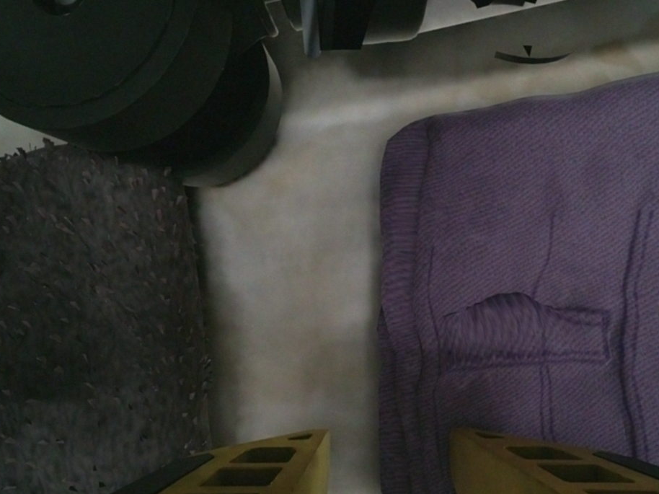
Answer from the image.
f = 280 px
* **EE-frame vertical error the spot at pixel (388,89):** up: 11.2 cm
* **fingertip advance needed to reach the spot at pixel (233,365):** 1.7 cm
* **L/R offset from the jaws to the spot at pixel (233,365):** left: 5.5 cm
